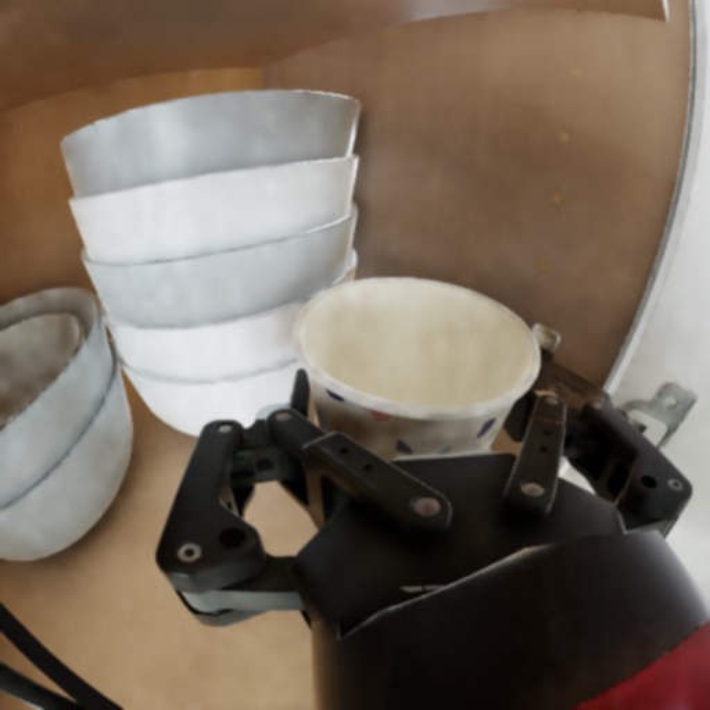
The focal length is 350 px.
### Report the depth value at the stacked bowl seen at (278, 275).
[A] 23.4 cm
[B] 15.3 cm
B

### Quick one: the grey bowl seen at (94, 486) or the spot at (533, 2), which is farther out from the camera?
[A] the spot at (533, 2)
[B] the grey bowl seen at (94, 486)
B

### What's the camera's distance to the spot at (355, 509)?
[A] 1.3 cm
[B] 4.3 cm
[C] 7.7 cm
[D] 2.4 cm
C

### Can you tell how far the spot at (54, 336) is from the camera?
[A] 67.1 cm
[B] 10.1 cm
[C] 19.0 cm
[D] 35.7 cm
C

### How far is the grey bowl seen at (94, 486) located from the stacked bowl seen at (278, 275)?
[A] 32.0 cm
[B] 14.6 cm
B

